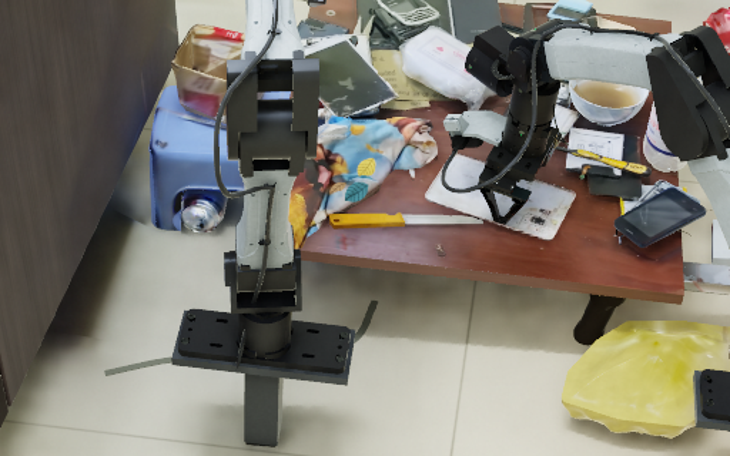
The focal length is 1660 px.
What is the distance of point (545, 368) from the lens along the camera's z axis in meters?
2.17

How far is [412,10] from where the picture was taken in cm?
244.1

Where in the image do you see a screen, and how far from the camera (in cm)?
[360,81], 231.6 cm

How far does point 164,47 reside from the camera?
242.4 cm

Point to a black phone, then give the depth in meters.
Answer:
(642,227), 2.133 meters

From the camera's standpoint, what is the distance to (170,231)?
2366 millimetres

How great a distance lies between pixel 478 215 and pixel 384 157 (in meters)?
0.16

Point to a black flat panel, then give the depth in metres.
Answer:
(633, 190), 2.211 metres

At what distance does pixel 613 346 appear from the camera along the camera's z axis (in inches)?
83.37

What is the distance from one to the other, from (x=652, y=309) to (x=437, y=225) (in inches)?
13.15

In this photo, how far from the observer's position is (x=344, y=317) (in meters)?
2.24

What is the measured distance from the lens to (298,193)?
7.076 feet

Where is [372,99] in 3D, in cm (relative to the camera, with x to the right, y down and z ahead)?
(1.1, -17.8, 228.5)

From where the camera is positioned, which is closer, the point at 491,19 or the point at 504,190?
the point at 504,190

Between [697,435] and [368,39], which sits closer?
[697,435]

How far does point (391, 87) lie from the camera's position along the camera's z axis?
7.559ft

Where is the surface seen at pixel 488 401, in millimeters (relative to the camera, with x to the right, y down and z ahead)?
(159, 223, 2134)

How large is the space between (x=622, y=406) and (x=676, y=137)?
1.283ft

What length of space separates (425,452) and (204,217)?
1.639 ft

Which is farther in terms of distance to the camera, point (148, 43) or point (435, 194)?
point (148, 43)
